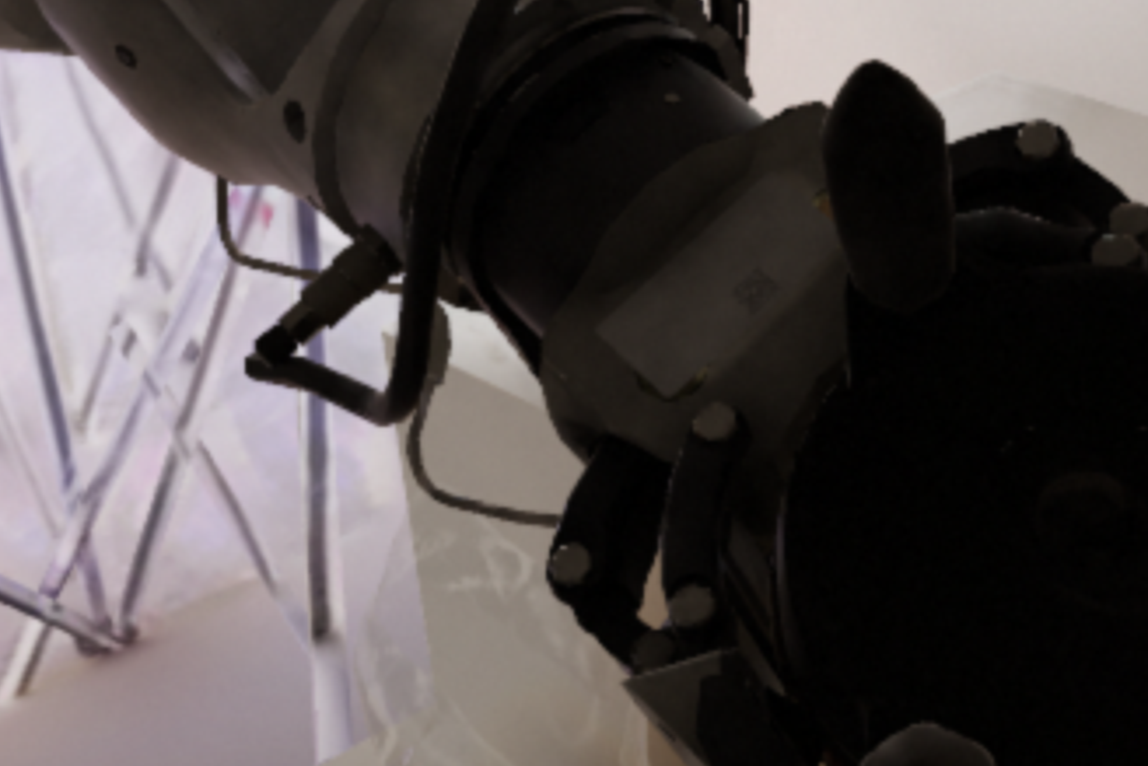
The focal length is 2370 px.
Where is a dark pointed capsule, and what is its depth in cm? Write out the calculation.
Location: (911, 222)
Edge pixels: (826, 193), (951, 179)
Size in the image = sqrt((951 - 826)**2 + (193 - 179)**2) = 126 px
Real size ~ 1.8 cm
Depth = focal length * real size / size in the image = 2370 * 1.8 / 126 = 33.9 cm
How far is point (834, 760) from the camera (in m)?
0.37
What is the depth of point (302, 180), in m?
0.45
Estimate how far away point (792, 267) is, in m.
0.40
